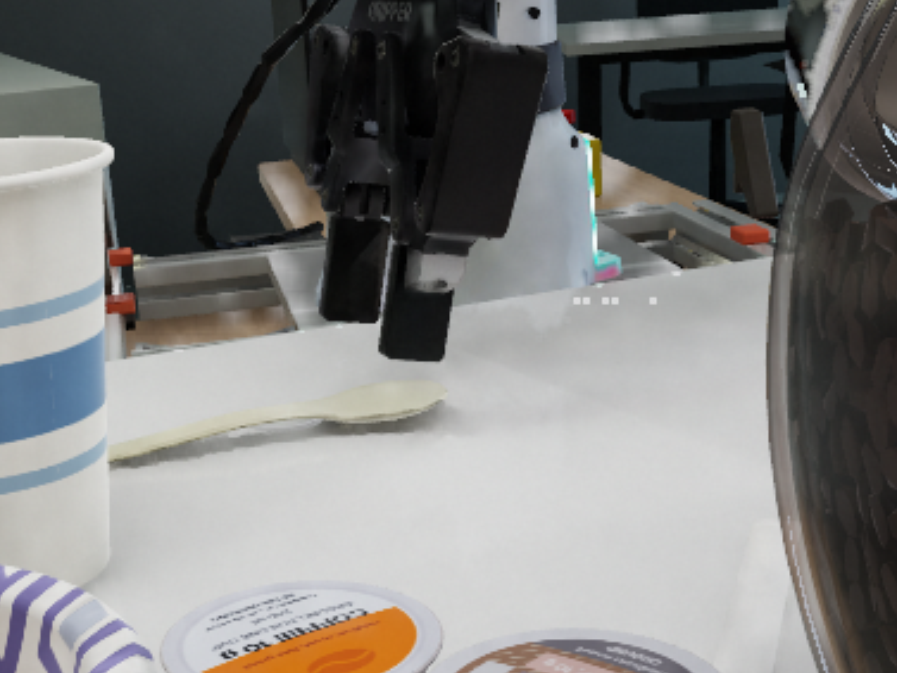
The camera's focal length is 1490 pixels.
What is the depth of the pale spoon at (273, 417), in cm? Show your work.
Actual span ≈ 11.5 cm
Opposite edges: (126, 440), (447, 392)
Apparent span = sqrt((447 - 126)^2 + (440 - 392)^2) = 325 px
Distance from the camera = focal length * actual span / apparent span = 1490 * 11.5 / 325 = 52.7 cm
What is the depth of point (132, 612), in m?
0.390
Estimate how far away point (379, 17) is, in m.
0.498
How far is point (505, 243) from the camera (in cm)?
83.2
